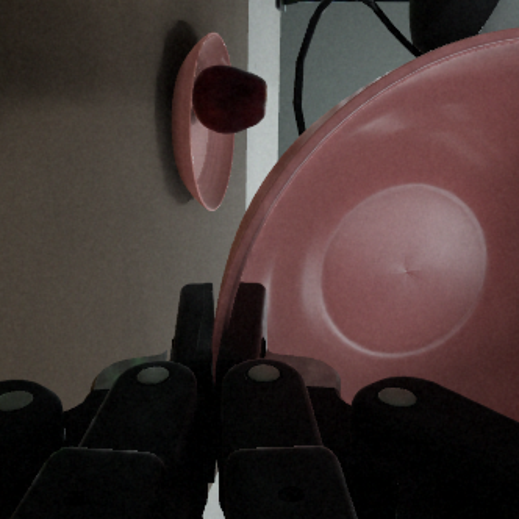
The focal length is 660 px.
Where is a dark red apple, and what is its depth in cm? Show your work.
Position in the image: (238, 89)
Endpoints: (229, 66), (229, 134)
Span in the image = 134 - 66 = 68 px
Physical span ~ 7.4 cm
Depth = focal length * physical span / span in the image = 660 * 7.4 / 68 = 71.8 cm
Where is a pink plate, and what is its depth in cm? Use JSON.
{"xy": [197, 155], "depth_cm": 77.8}
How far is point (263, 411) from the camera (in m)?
0.082
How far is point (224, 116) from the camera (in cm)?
72.3
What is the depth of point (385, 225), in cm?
16.8
